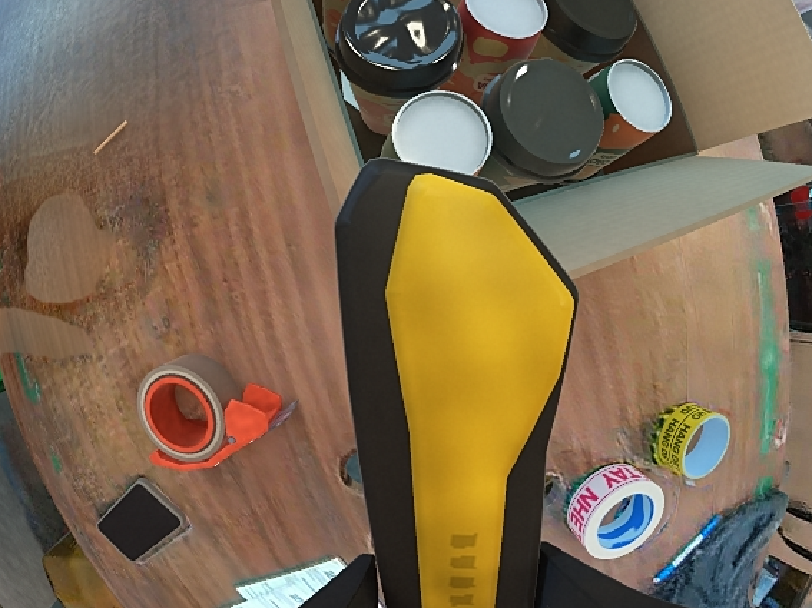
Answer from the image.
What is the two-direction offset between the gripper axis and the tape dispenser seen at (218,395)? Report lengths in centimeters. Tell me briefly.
It's 18.5 cm to the left and 4.2 cm down.
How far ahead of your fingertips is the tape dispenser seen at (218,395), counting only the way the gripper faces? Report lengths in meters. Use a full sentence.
The fingertips would draw even with the tape dispenser seen at (218,395) after a forward move of 0.229 m.
